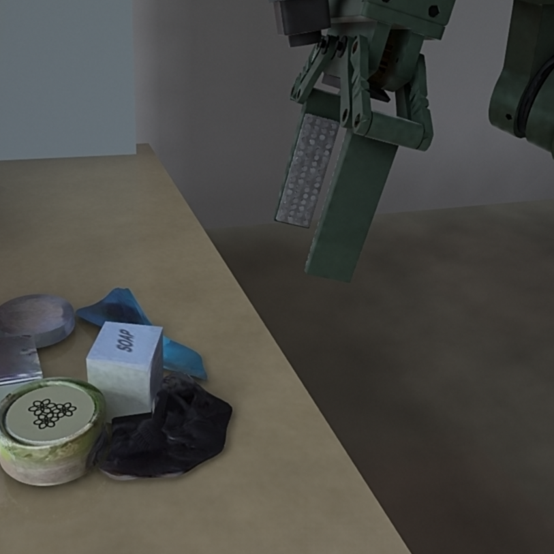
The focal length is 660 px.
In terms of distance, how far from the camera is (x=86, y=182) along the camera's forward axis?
1051mm

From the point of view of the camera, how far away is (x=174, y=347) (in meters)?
0.669

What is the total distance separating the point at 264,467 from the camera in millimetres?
535

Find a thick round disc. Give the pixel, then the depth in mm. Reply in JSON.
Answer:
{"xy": [52, 323], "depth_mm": 661}

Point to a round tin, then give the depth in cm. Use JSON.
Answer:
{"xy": [75, 460], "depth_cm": 50.0}

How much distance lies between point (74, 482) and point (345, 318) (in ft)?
4.072

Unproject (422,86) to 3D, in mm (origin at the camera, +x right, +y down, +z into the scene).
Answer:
(66, -85, 298)

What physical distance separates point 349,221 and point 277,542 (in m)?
0.269

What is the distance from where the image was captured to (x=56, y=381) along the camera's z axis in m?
0.548

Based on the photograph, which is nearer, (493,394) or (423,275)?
(493,394)

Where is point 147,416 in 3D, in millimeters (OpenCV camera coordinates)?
(-107, 115, 545)

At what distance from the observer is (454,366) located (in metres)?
1.550

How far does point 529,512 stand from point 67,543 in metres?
0.957

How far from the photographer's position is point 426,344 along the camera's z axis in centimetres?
162.3

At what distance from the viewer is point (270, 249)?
2023 millimetres

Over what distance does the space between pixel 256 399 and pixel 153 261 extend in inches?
11.56

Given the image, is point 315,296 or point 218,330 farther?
point 315,296

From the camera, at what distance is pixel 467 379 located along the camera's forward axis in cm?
150.9

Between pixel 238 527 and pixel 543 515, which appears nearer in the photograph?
pixel 238 527
